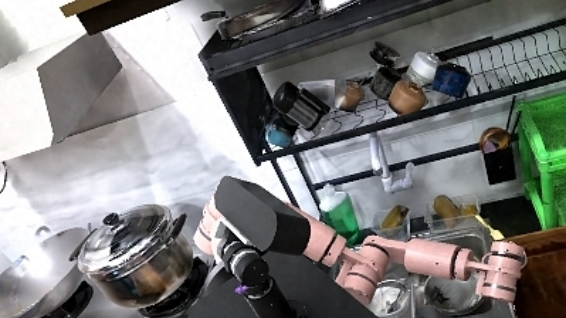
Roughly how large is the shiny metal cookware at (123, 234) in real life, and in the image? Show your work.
Real size ~ 27.2 cm
Opposite edges: (78, 265), (165, 207)
Apparent size = sqrt((165 - 78)**2 + (265 - 207)**2) = 105 px
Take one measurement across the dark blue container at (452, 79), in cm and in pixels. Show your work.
Real size ~ 7.6 cm
Opposite edges: (434, 73), (467, 85)
Apparent size = sqrt((467 - 434)**2 + (85 - 73)**2) = 35 px
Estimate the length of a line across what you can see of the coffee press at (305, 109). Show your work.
Real size ~ 13.5 cm
Opposite edges: (277, 89), (326, 124)
Apparent size = sqrt((326 - 277)**2 + (124 - 89)**2) = 60 px
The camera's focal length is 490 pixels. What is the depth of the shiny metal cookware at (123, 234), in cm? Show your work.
Distance = focal length * real size / apparent size = 490 * 27.2 / 105 = 126.9 cm
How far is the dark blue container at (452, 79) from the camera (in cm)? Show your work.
Distance = focal length * real size / apparent size = 490 * 7.6 / 35 = 106.4 cm
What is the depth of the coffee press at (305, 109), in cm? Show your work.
Distance = focal length * real size / apparent size = 490 * 13.5 / 60 = 110.2 cm
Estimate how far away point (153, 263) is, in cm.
128.2
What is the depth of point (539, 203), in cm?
131.9
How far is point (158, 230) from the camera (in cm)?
128.6
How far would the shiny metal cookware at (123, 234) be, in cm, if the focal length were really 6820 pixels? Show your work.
Distance = focal length * real size / apparent size = 6820 * 27.2 / 105 = 1766.7 cm
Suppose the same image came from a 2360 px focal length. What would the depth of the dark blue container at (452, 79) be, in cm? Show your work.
Distance = focal length * real size / apparent size = 2360 * 7.6 / 35 = 512.5 cm
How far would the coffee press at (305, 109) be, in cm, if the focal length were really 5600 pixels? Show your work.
Distance = focal length * real size / apparent size = 5600 * 13.5 / 60 = 1260.0 cm
